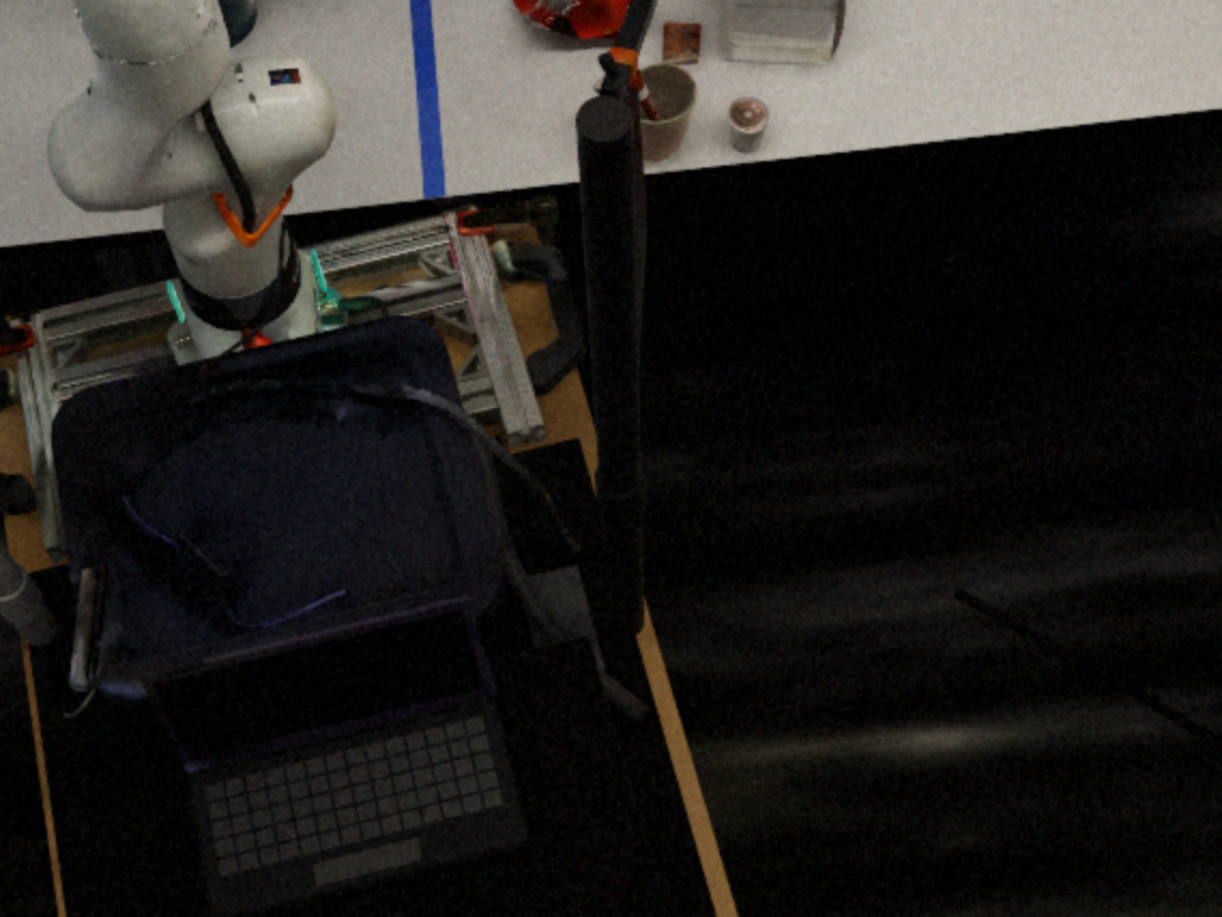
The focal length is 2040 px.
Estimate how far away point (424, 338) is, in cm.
189.9
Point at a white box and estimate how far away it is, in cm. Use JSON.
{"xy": [791, 16], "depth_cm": 215.8}
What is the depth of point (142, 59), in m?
1.608
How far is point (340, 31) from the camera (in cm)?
229.1
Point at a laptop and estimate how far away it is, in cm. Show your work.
Pixel: (372, 754)
Endpoints: (191, 797), (498, 718)
Span in pixels = √((498 − 191)² + (797 − 718)²) = 317 px
Physical span ≈ 26.9 cm
Distance = focal length × physical span / span in pixels = 2040 × 26.9 / 317 = 173.1 cm
